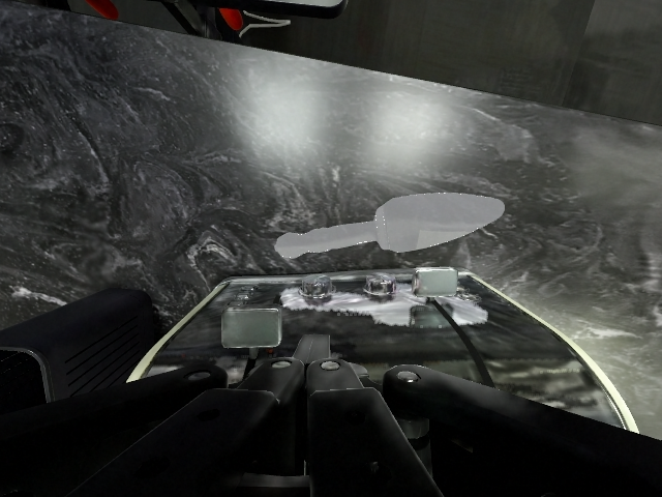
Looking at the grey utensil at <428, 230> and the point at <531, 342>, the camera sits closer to the point at <531, 342>.
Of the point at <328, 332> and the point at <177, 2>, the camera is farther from the point at <177, 2>.
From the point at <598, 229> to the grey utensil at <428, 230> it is 18 cm.
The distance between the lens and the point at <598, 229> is 26 cm.
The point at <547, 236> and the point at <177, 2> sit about 48 cm from each other.
